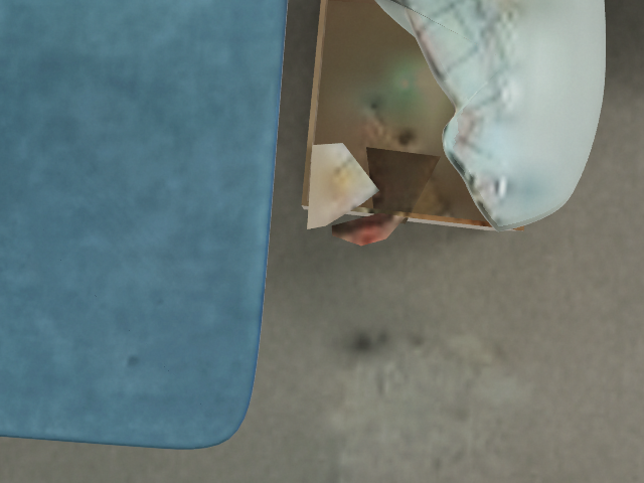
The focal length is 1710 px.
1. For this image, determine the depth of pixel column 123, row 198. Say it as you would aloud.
eight hundred seventy-nine millimetres
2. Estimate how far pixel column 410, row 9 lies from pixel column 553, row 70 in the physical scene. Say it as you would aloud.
one hundred nineteen millimetres
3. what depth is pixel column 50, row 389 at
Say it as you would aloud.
eight hundred eighty millimetres
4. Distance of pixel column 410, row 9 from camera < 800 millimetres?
nope
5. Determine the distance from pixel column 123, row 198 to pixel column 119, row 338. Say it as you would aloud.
seventy-two millimetres
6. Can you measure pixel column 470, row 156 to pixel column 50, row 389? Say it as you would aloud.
five hundred twelve millimetres
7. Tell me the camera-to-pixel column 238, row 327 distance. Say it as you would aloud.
eight hundred eighty millimetres
